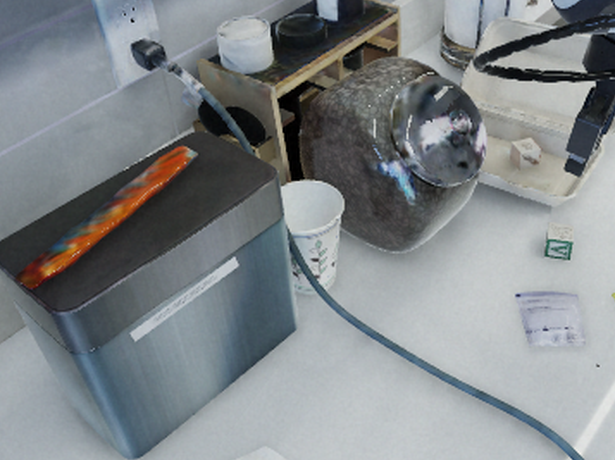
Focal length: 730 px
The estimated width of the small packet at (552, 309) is 0.064 m.
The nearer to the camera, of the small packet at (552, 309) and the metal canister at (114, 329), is the metal canister.
